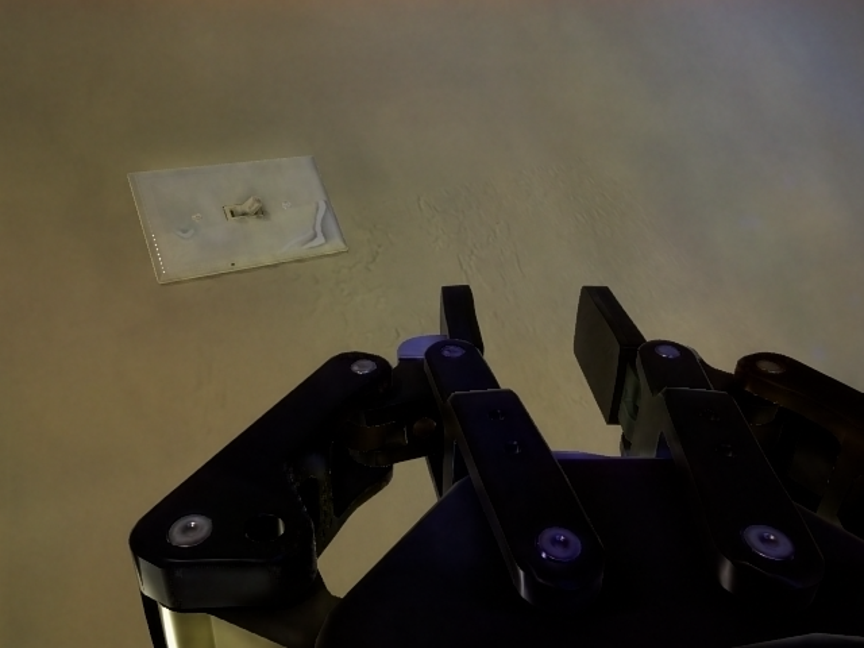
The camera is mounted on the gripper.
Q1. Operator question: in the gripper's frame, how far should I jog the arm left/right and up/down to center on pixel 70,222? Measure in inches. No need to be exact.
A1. 9 in to the left, then 1 in down.

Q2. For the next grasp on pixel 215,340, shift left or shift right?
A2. Left.

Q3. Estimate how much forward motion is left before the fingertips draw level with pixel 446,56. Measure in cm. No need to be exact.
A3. Approx. 44 cm.

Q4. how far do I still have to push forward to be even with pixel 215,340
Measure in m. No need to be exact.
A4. Approx. 0.19 m.

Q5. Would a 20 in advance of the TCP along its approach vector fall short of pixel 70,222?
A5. Nope.

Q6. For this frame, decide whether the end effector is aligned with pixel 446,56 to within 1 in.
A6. Nope.

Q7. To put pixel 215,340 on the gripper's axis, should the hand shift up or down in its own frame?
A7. Down.

